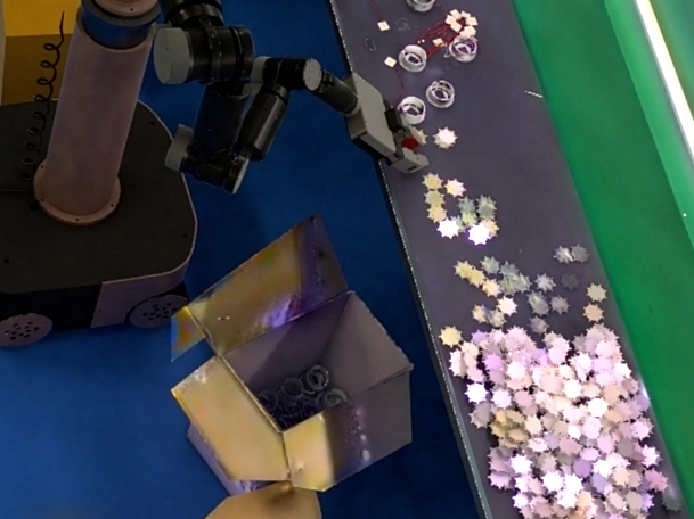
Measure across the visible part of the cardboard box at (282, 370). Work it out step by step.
True span: about 48.2 cm
Edge pixels: (224, 277), (348, 477)
Span in pixels = sqrt((348 - 224)^2 + (477 - 277)^2) = 235 px
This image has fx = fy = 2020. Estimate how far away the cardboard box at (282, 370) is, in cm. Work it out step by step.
Depth = focal length * true span / span in pixels = 2020 * 48.2 / 235 = 414.3 cm
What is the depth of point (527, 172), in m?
4.096
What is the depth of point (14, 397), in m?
4.416
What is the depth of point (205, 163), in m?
3.603
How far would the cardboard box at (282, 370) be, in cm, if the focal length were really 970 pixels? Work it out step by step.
Depth = focal length * true span / span in pixels = 970 * 48.2 / 235 = 199.0 cm
